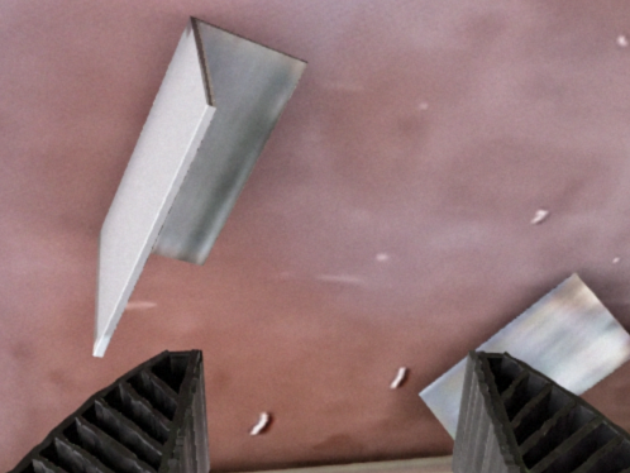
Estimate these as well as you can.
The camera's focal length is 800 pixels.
Please tell me the depth of pixel (x=199, y=105) as seen from the camera. Give it in metres. -> 0.13 meters.
From the camera, how far is pixel (x=205, y=214), in metres? -> 0.18 meters.
How far into the scene is pixel (x=189, y=43), counting from the camera, in metres? -> 0.15 meters.
Let me know the depth of pixel (x=235, y=144). Give it in metres. -> 0.17 meters.
What is the distance between the camera and pixel (x=66, y=430), in metres? -> 0.11 meters.
Estimate the real-world distance between pixel (x=205, y=214) and pixel (x=158, y=94). Give it in metres. -> 0.03 meters.
Please tell me the depth of pixel (x=158, y=94) as seen from the camera. Give it in metres. -> 0.16 meters.
